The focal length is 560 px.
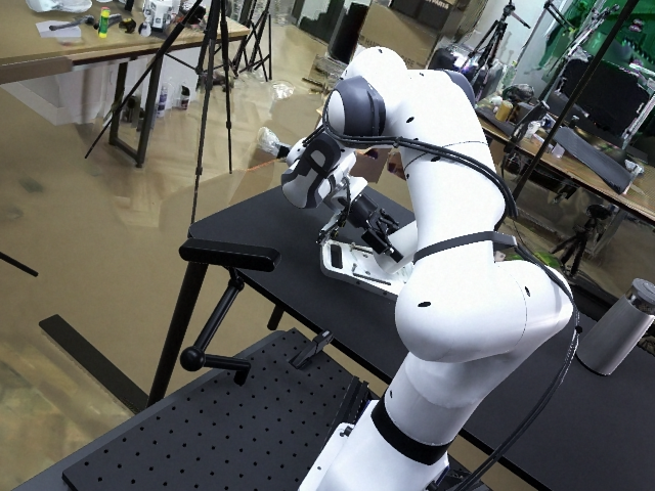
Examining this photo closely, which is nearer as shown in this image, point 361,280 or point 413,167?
point 413,167

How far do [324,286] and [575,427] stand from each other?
1.960ft

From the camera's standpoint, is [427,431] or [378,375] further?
[378,375]

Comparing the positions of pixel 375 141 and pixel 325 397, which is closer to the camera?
pixel 375 141

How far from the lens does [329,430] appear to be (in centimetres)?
94.3

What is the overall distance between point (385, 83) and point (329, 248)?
628 mm

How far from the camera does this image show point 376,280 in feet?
4.33

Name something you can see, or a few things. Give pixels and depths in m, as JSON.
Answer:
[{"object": "grey flask lid", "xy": [647, 292], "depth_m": 1.242}, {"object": "silver flask", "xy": [628, 330], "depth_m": 1.275}]

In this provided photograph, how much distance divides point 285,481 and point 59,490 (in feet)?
1.00

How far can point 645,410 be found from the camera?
1296 millimetres

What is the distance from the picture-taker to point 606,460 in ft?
3.66

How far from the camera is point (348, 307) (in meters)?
1.23

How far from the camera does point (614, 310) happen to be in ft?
4.26

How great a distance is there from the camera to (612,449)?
3.766 feet

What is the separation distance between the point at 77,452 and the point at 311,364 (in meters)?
0.42

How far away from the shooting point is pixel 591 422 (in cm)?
119.3

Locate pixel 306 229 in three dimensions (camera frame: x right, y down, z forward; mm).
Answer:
(-53, -40, 1427)

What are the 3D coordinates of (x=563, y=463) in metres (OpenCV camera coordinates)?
(0.446, 0.413, 1.067)
